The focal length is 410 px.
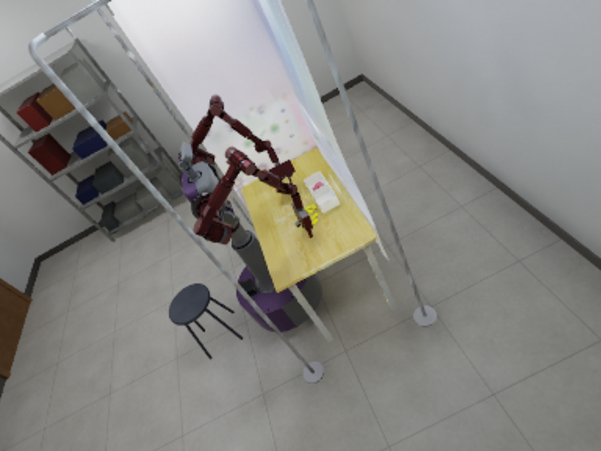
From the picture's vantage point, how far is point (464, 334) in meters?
2.354

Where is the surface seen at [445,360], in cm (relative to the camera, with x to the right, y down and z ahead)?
(81.1, 76.1, 229.6)

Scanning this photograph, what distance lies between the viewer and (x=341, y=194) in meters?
2.429

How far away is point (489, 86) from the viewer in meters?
2.414

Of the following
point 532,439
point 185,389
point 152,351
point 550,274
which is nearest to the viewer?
point 532,439

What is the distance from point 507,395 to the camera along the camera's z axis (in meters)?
2.067

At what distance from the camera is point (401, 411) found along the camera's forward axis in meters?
2.211

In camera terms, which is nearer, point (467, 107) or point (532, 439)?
point (532, 439)

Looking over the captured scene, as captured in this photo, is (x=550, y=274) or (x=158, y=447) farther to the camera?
(x=158, y=447)

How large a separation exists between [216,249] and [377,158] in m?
1.697

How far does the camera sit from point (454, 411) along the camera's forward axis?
2112 millimetres

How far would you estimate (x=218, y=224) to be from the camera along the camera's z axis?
6.373 ft

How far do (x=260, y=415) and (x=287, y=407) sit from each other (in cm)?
18.1

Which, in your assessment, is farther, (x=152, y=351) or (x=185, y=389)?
(x=152, y=351)

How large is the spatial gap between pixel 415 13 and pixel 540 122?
121.3 cm

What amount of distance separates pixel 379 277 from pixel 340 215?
44.1 centimetres

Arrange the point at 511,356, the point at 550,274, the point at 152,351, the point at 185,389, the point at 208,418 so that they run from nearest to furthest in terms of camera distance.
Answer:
1. the point at 511,356
2. the point at 550,274
3. the point at 208,418
4. the point at 185,389
5. the point at 152,351

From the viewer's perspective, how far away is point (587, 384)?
197.0 centimetres

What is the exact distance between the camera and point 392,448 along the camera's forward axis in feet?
6.915

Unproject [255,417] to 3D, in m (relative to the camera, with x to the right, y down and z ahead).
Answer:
(-0.278, 1.188, 2.510)

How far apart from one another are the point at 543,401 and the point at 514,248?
0.945 metres

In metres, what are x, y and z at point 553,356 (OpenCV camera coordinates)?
(1.293, 0.670, 2.105)

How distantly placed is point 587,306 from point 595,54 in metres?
1.306
